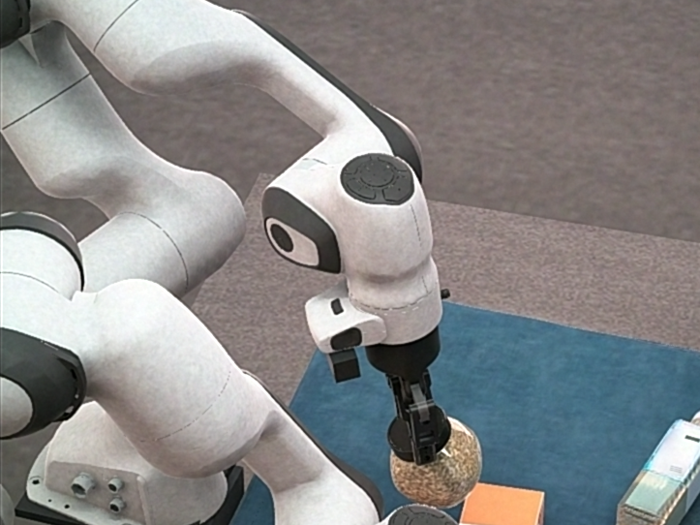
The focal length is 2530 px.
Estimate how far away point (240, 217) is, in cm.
269.7
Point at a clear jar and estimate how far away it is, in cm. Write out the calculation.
Pixel: (459, 466)
Endpoints: (400, 491), (479, 443)
Apparent size = √((479 - 400)² + (491 - 443)²) = 92 px
Real size ≈ 9.6 cm
Depth = focal length × real size / apparent size = 2530 × 9.6 / 92 = 264.0 cm
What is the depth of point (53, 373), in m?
2.012
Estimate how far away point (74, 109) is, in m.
2.585
